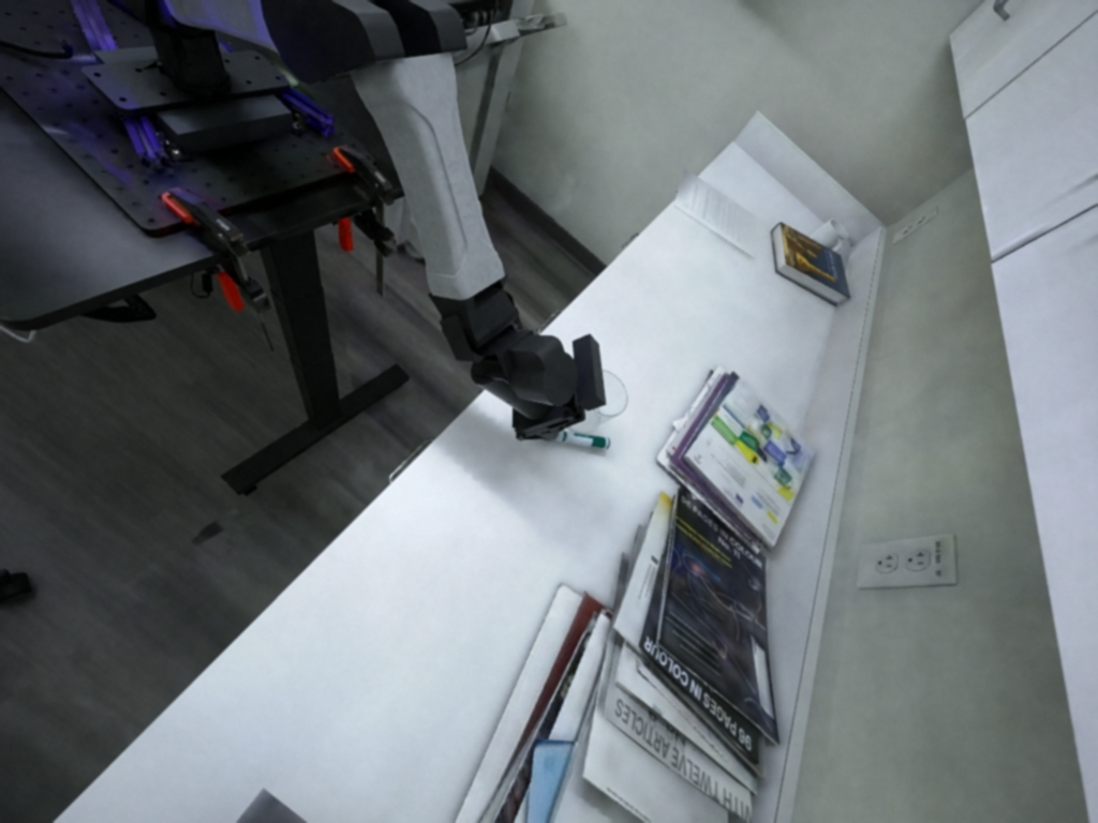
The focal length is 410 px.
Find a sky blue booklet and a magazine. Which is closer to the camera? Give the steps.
Sky blue booklet: at (550, 776), depth ≈ 41.8 cm
Magazine: at (635, 667), depth ≈ 47.0 cm
Compare the depths: 41.8 < 47.0
Closer: sky blue booklet
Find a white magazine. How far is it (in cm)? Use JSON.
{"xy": [685, 761], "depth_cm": 44.9}
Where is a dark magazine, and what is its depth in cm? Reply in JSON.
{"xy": [693, 614], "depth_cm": 54.0}
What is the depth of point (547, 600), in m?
0.551
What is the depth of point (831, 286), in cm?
117.4
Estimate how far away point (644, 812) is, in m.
0.396
